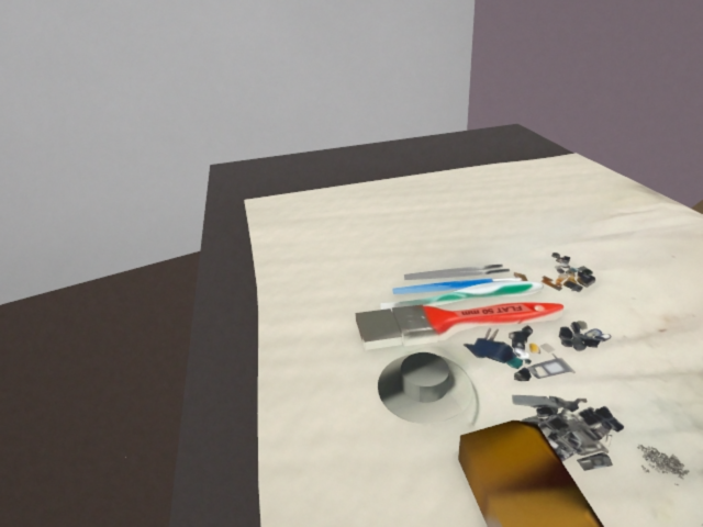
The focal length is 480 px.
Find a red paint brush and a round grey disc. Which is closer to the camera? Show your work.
Red paint brush: at (436, 328), depth ≈ 46.6 cm
Round grey disc: at (423, 395), depth ≈ 39.8 cm
Compare the depths: 39.8 < 46.6
Answer: round grey disc
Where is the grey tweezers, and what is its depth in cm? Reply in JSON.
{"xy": [437, 275], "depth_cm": 56.0}
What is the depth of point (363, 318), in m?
0.49
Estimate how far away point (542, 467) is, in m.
0.32
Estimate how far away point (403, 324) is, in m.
0.47
